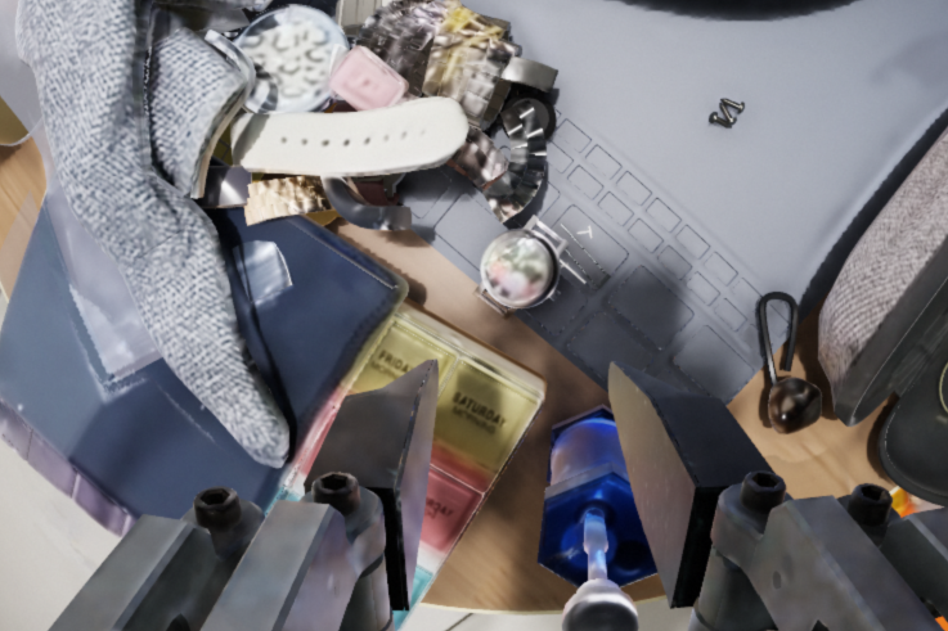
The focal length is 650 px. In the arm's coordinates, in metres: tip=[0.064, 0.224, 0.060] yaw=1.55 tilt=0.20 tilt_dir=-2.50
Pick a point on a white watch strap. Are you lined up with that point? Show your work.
White watch strap: at (323, 147)
Spot straight below the gripper: (544, 308)
Offset right in the image ≈ -0.068 m
Offset up in the image ≈ 0.055 m
Image right, in the arm's axes = (cos(yaw), sin(yaw)) = (cos(1.55), sin(1.55)) = (0.021, 1.000)
Image up, in the arm's axes = (-sin(yaw), cos(yaw)) = (-1.000, 0.021)
Move = offset right × image right + offset up × image up = -0.068 × (0.021, 1.000) + 0.055 × (-1.000, 0.021) = (-0.056, -0.067) m
Target = tip + move = (0.064, 0.224) + (-0.056, -0.067) = (0.008, 0.157) m
Length of the move = √((-0.056)² + (-0.067)²) = 0.087 m
Lined up (within 0.02 m)? 0.087 ≥ 0.02, so no
